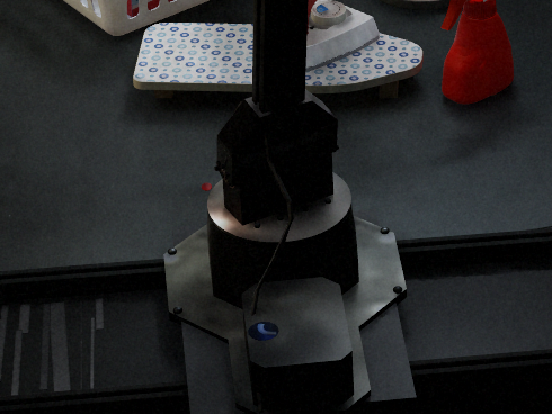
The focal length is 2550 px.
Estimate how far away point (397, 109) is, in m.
2.475
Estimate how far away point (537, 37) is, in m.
2.581
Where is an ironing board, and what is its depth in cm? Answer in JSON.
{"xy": [199, 68], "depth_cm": 247.9}
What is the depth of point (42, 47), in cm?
258.7
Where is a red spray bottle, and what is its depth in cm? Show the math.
Location: (475, 48)
Endpoints: (446, 57), (512, 59)
Size in the image = √((512 − 446)² + (59 − 57)²) = 66 px
Actual size ≈ 6.8 cm
Distance from the camera = focal length × actual size / size in the image = 2550 × 6.8 / 66 = 262.7 cm
